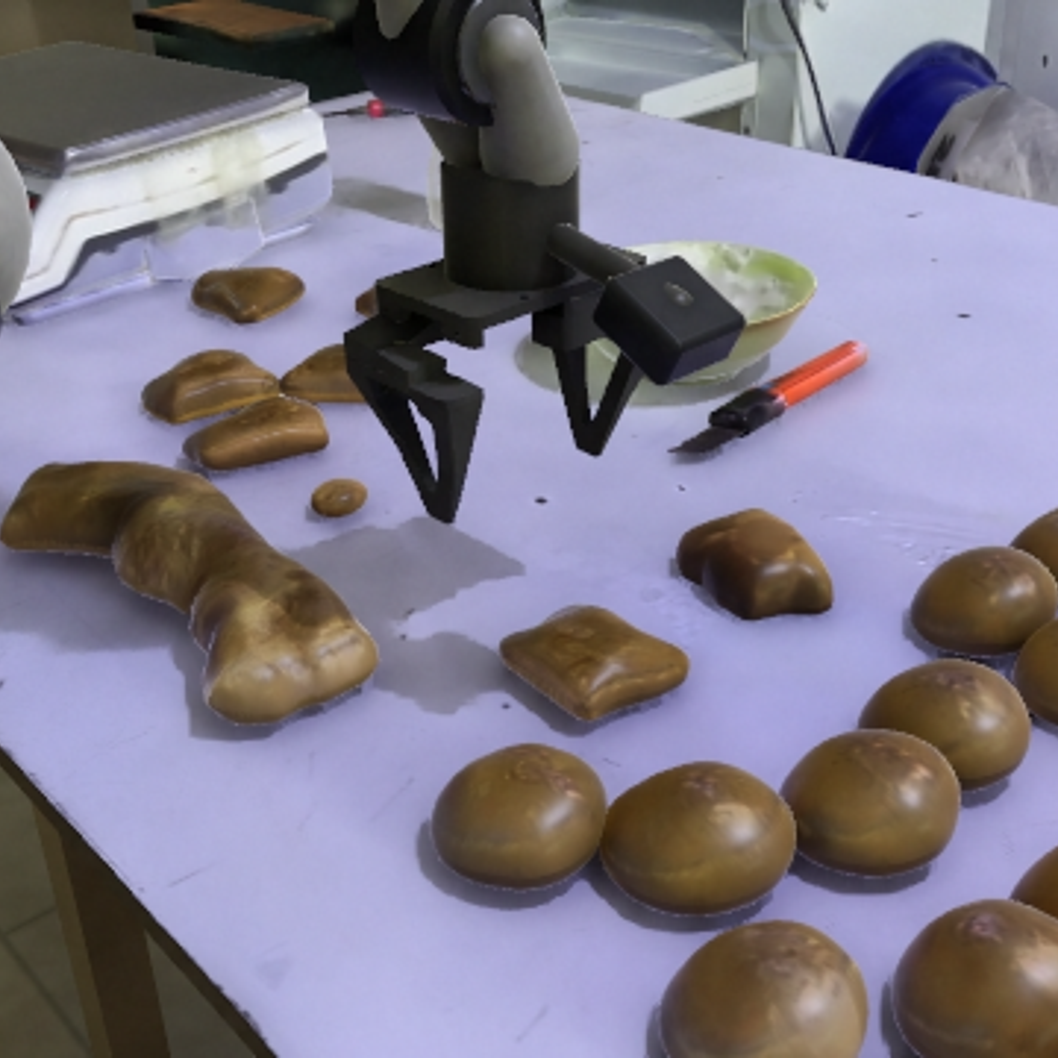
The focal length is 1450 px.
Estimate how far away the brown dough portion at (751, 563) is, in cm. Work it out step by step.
Actual size ≈ 7.0 cm
Opposite edges: (679, 569), (822, 559)
Size in the image = √((822 - 679)² + (569 - 559)²) = 143 px
Depth = focal length · actual size / size in the image = 1450 · 7.0 / 143 = 71.0 cm
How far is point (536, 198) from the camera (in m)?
0.568
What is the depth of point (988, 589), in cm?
63.0
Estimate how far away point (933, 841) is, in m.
0.512
